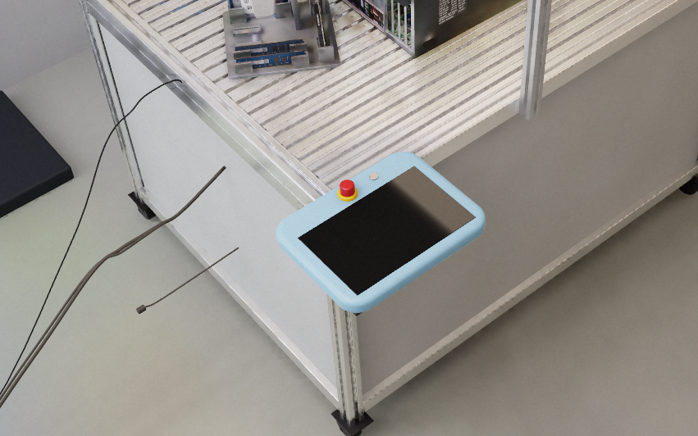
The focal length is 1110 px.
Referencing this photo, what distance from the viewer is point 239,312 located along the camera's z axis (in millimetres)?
2793

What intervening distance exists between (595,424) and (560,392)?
0.361 feet

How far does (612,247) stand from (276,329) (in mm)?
925

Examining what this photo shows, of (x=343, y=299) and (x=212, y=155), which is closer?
(x=343, y=299)

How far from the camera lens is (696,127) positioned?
2.739m

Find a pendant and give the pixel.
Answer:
(396, 232)

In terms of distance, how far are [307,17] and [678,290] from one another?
1.194m

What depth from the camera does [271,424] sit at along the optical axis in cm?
257.1

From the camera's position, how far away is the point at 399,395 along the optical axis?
260.4 centimetres

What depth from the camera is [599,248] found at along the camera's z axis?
2.868m

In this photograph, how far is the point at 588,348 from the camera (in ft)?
8.736

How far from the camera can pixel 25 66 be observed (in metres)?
3.408

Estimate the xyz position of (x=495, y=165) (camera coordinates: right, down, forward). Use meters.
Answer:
(0.295, -0.106, 2.220)

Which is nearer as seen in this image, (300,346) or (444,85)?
(444,85)

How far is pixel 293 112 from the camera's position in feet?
6.880

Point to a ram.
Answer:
(279, 60)

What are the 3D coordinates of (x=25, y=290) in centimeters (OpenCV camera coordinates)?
(-83.3, 18.7, 287.8)

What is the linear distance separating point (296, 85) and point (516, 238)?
0.645 m
